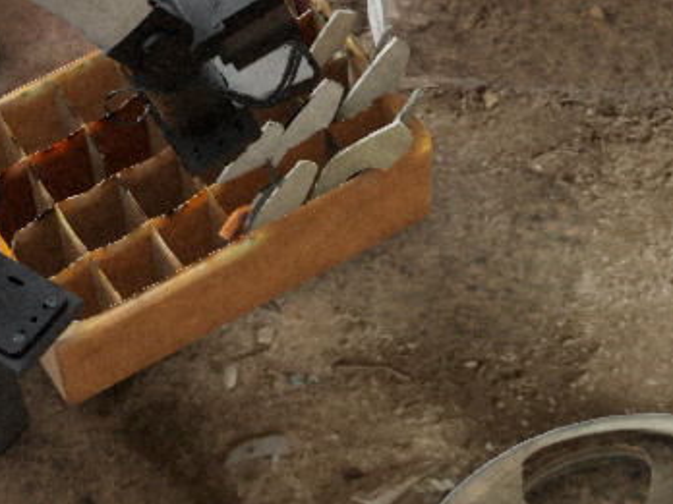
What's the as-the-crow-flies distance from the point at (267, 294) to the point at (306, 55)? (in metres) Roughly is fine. 0.3m
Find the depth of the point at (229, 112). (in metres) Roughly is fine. 2.4m
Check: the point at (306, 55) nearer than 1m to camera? no
